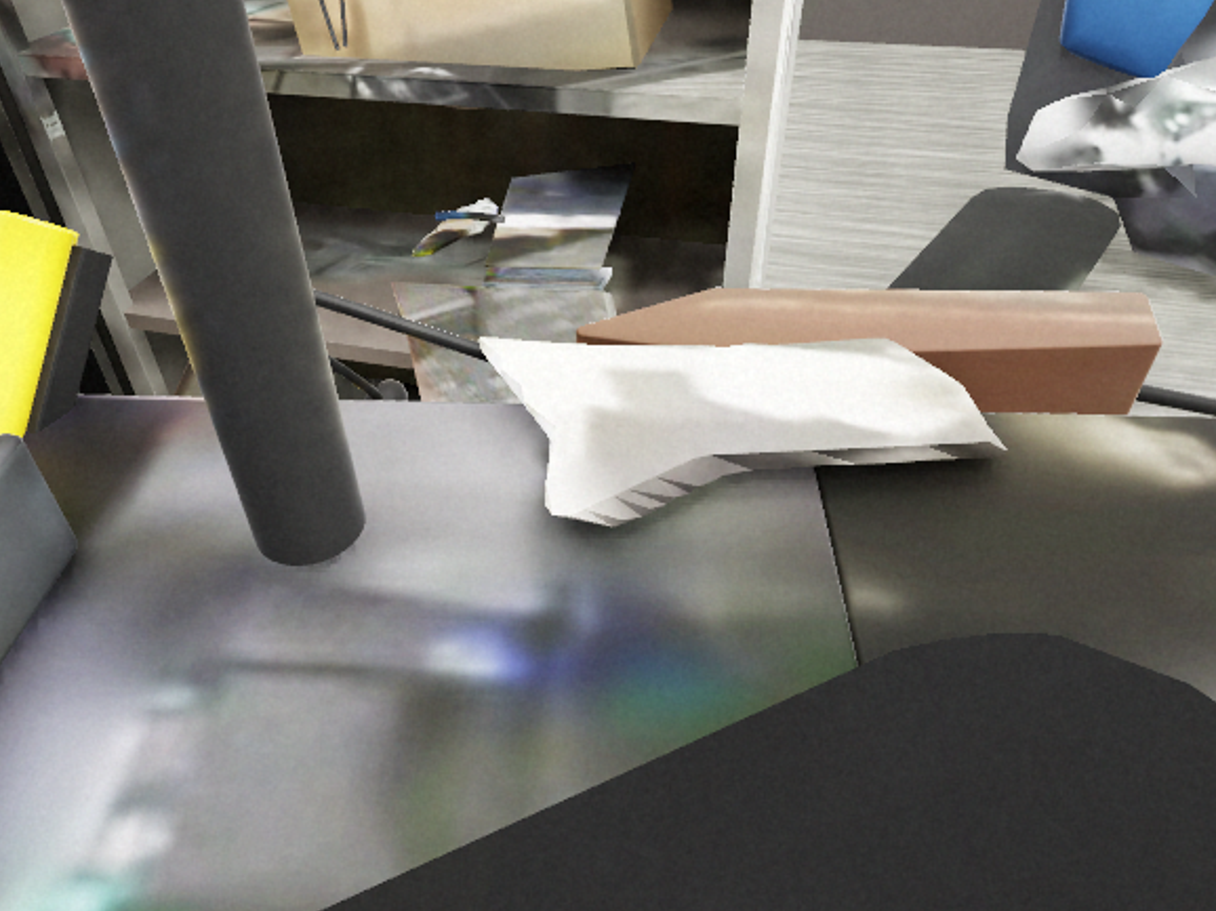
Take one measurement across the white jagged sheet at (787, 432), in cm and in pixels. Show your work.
Real size ≈ 12.1 cm
Edges: (545, 432), (992, 432)
Size in the image = 992 - 545 = 447 px
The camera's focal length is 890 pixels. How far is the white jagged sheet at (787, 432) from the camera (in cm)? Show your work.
Depth = focal length × real size / size in the image = 890 × 12.1 / 447 = 24.1 cm
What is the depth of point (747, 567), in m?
0.23
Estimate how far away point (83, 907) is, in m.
0.17
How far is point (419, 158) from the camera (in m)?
1.52
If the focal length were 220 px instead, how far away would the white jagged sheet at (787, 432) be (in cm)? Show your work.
Depth = focal length × real size / size in the image = 220 × 12.1 / 447 = 6.0 cm
